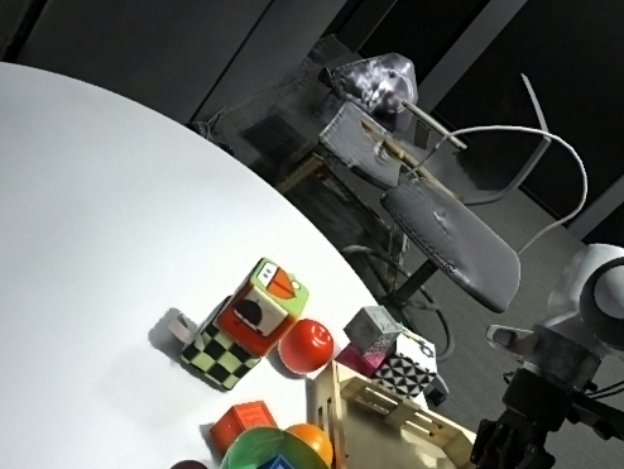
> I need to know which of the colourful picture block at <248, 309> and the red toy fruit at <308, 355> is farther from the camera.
The red toy fruit, I'd say.
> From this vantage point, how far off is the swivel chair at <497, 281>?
Around 224.2 cm.
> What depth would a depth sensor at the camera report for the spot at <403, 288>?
The depth is 250.8 cm.
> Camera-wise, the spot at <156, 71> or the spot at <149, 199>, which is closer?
The spot at <149, 199>, it seems.
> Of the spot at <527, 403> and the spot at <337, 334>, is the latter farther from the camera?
yep
